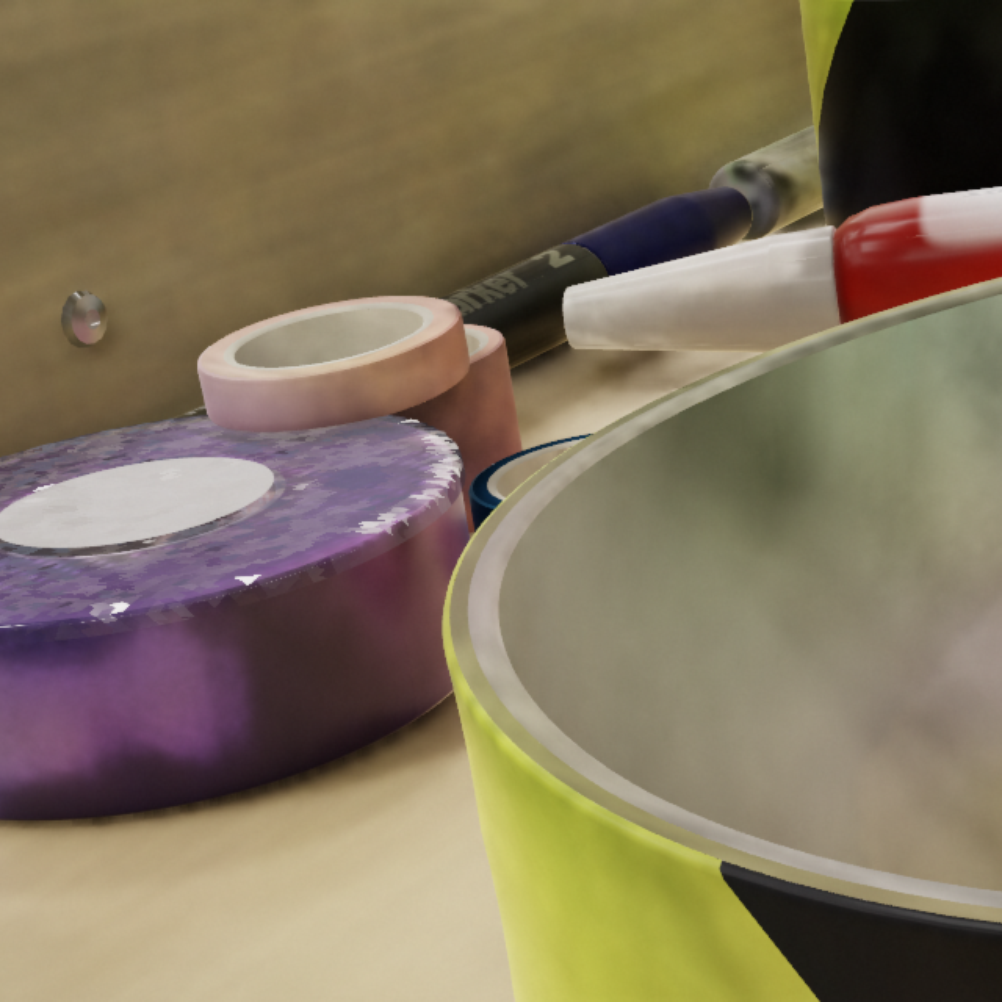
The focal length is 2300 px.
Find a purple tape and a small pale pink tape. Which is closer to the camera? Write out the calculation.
Purple tape: pixel (168, 539), depth ≈ 24.0 cm
Small pale pink tape: pixel (396, 334), depth ≈ 29.5 cm
Comparison: 24.0 < 29.5
Closer to the camera: purple tape
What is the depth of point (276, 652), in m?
0.226
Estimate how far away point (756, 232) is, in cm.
42.2
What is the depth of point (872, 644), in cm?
14.4
